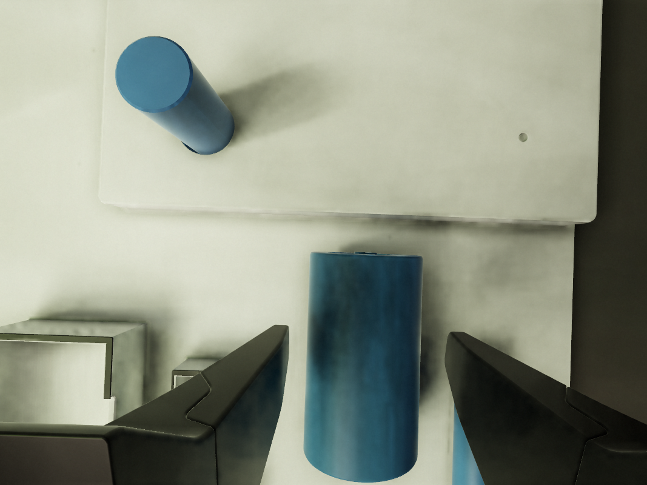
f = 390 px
the large blue cylinder seen at (355, 384) camera range - 10 centimetres.
the spot at pixel (295, 338) z-depth - 13 centimetres.
the spot at pixel (532, 160) distance from viewpoint - 12 centimetres.
camera-to-spot at pixel (349, 128) distance - 12 centimetres.
the spot at pixel (57, 295) z distance from camera - 13 centimetres.
distance between the large blue cylinder seen at (355, 384) and the spot at pixel (295, 338) - 4 centimetres.
line length the spot at pixel (57, 295) to the spot at pixel (349, 128) - 11 centimetres.
camera range to the spot at pixel (222, 277) - 13 centimetres.
